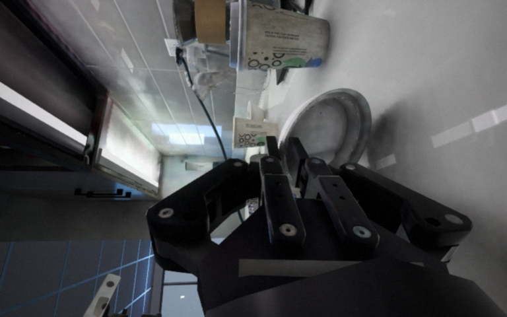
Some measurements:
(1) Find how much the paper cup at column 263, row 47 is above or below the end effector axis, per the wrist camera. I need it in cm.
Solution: up: 6.6 centimetres
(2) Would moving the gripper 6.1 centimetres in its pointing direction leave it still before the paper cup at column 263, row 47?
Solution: yes
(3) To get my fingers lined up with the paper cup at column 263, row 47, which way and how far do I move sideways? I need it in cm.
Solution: left: 0.5 centimetres
